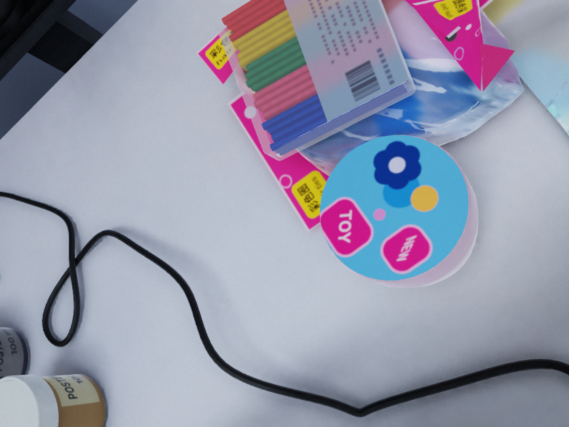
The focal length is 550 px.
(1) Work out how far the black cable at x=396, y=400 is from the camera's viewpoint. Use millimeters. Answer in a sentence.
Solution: The range from the camera to the black cable at x=396, y=400 is 281 mm.
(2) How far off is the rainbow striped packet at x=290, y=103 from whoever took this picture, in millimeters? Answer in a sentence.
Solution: Relative to the camera, the rainbow striped packet at x=290, y=103 sits at a depth of 271 mm.
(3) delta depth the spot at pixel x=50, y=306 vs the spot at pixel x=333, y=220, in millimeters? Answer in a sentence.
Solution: The distance from the camera to the spot at pixel x=50, y=306 exceeds that to the spot at pixel x=333, y=220 by 149 mm.
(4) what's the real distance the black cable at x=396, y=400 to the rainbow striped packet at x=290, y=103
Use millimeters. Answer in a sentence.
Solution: In the real scene, the black cable at x=396, y=400 and the rainbow striped packet at x=290, y=103 are separated by 157 mm, point to point.
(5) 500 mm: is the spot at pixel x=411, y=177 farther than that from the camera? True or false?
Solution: false
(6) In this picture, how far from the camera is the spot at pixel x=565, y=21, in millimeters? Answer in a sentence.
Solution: The photo places the spot at pixel x=565, y=21 at a depth of 274 mm.
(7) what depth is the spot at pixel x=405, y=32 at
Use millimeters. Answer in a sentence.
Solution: The depth of the spot at pixel x=405, y=32 is 277 mm.
